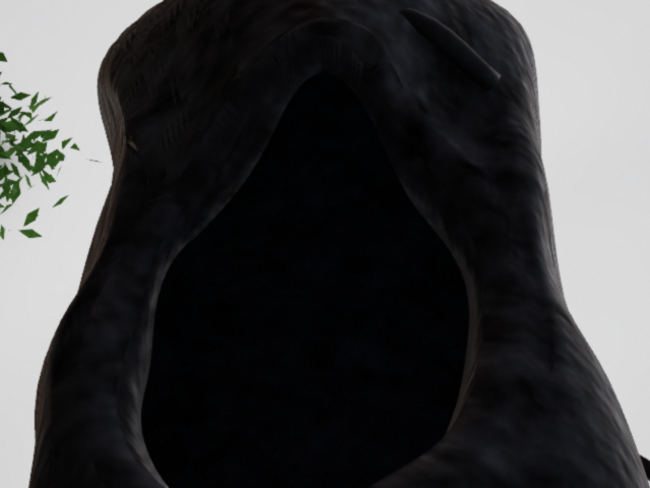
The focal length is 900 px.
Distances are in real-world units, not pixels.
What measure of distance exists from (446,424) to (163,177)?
7.4cm

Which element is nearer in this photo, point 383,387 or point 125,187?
point 125,187

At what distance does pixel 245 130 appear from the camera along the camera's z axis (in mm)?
147

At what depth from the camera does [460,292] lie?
0.205m

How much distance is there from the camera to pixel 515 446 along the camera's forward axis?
9.8cm

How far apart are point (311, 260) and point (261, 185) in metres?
0.032

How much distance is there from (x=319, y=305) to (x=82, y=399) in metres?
0.099

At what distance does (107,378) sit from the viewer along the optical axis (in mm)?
110

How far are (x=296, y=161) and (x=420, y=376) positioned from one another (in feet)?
0.249

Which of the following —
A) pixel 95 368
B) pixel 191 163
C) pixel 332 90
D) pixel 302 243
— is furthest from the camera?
pixel 332 90

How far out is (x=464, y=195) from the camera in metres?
0.142

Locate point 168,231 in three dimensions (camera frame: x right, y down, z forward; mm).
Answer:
(-25, -2, 141)

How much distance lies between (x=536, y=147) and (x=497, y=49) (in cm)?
2.3

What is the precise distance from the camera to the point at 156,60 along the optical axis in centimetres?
16.7

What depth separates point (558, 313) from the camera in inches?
5.04

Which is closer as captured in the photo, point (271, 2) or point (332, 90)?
point (271, 2)

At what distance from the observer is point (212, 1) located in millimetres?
164

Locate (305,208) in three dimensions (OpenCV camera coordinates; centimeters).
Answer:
(-0.5, -0.9, 22.5)

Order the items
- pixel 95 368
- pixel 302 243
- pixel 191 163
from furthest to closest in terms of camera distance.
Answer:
pixel 302 243, pixel 191 163, pixel 95 368

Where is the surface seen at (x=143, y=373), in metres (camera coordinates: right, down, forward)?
(-0.025, 0.018, 0.123)

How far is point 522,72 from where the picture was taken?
0.175m

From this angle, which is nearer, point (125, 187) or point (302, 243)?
point (125, 187)
